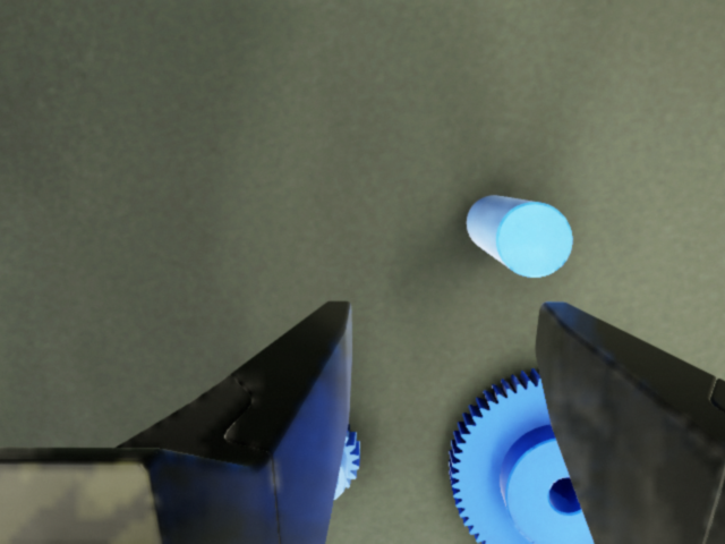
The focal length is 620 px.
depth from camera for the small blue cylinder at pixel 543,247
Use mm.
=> Approx. 131 millimeters
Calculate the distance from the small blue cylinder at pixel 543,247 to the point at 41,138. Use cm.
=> Approx. 14.6 centimeters
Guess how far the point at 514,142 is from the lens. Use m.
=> Approx. 0.178 meters
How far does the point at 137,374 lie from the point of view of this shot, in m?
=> Approx. 0.192 meters
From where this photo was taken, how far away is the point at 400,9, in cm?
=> Approx. 17.4 centimeters
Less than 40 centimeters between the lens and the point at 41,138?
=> Yes
